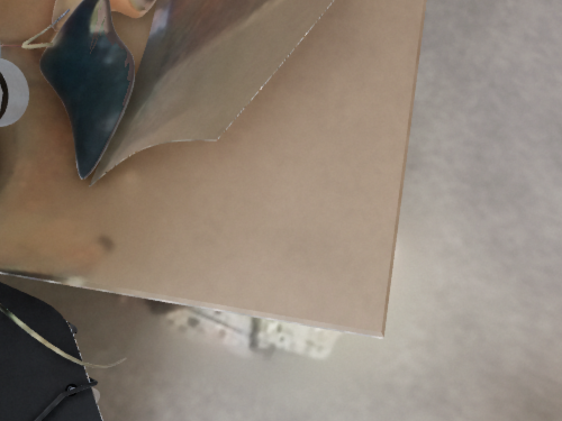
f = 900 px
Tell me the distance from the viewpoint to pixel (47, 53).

86.0 cm

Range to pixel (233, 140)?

88.6 cm

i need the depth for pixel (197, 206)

86.8 cm

